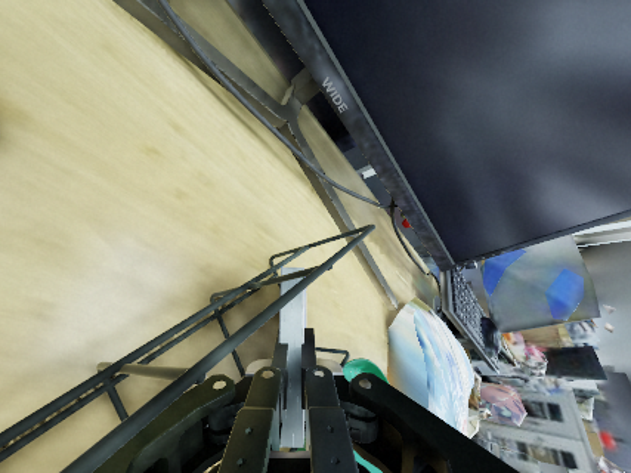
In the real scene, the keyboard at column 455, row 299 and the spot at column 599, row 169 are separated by 275mm, point to point.
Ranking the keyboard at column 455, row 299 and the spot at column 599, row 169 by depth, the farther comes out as the keyboard at column 455, row 299.
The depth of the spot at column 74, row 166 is 128mm.
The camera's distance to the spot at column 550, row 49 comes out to 216mm.
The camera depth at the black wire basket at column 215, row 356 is 60mm.
